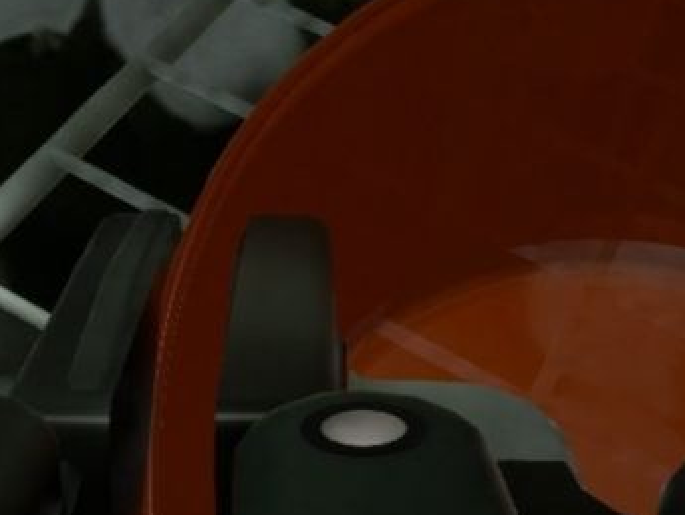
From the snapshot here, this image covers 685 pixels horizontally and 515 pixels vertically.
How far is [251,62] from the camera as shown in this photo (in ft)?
1.372

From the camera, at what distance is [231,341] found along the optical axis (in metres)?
0.074

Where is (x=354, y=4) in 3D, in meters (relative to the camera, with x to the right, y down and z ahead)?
(0.004, -0.092, 0.451)

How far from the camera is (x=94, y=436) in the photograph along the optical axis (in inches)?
2.56

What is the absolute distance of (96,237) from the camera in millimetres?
92

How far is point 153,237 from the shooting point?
91 millimetres

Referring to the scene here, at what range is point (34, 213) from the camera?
0.362 m

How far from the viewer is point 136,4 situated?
0.409m

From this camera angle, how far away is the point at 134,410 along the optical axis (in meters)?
0.074

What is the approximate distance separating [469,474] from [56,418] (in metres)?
0.023

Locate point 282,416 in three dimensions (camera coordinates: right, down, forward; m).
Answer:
(-0.003, 0.007, 0.059)

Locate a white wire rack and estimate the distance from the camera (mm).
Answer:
[88, 122], 201 mm
